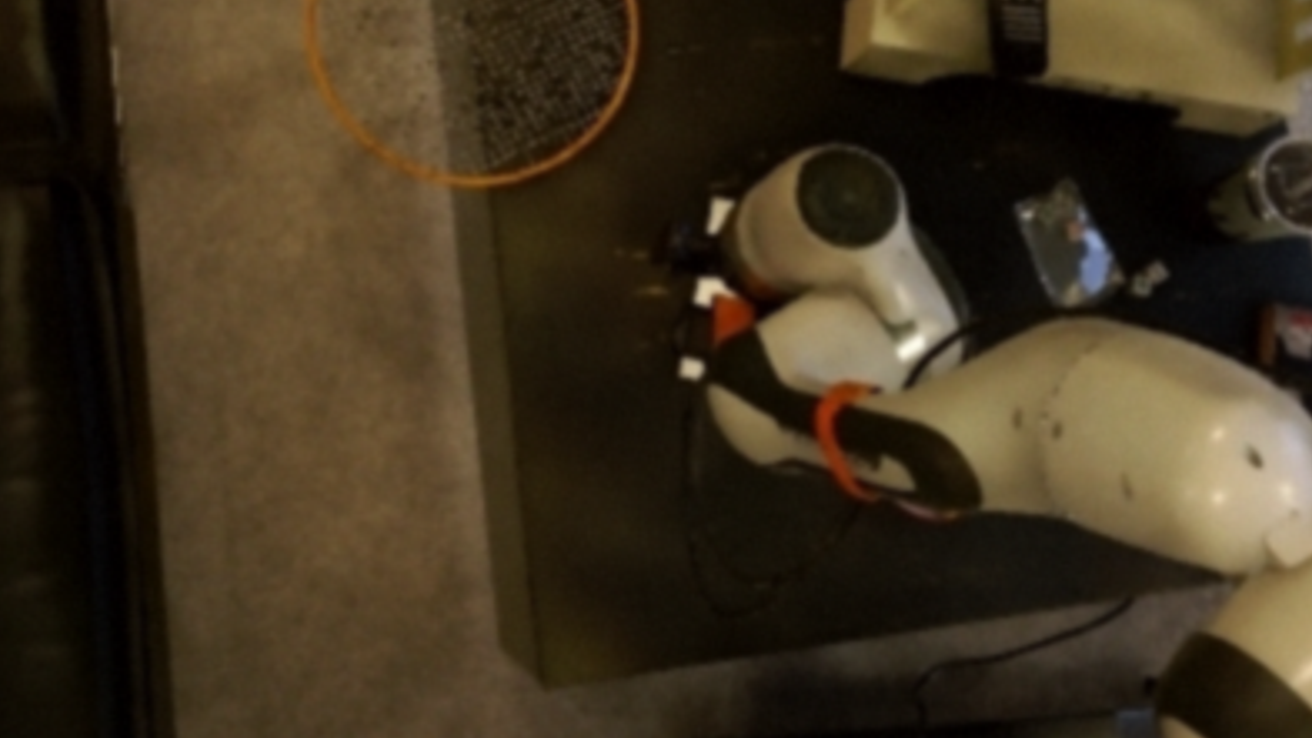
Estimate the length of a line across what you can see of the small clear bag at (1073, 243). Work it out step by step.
Physical size ≈ 6.9 cm
Edge pixels: (1034, 263), (1097, 232)
Size in the image = sqrt((1097 - 1034)^2 + (263 - 232)^2) = 70 px
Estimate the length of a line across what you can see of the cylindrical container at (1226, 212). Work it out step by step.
Physical size ≈ 6.3 cm
Edge pixels: (1212, 177), (1238, 241)
Size in the image = sqrt((1238 - 1212)^2 + (241 - 177)^2) = 69 px
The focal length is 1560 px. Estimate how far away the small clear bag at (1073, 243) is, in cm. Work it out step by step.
Distance from the camera = focal length * physical size / size in the image = 1560 * 6.9 / 70 = 153.8 cm
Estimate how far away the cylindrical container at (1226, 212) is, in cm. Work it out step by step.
Distance from the camera = focal length * physical size / size in the image = 1560 * 6.3 / 69 = 142.4 cm
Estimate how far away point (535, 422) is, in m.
1.360
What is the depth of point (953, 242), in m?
1.460
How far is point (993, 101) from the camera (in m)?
1.496
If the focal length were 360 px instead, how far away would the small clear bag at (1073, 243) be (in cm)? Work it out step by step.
Distance from the camera = focal length * physical size / size in the image = 360 * 6.9 / 70 = 35.5 cm
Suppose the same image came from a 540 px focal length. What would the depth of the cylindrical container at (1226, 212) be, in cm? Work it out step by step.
Distance from the camera = focal length * physical size / size in the image = 540 * 6.3 / 69 = 49.3 cm
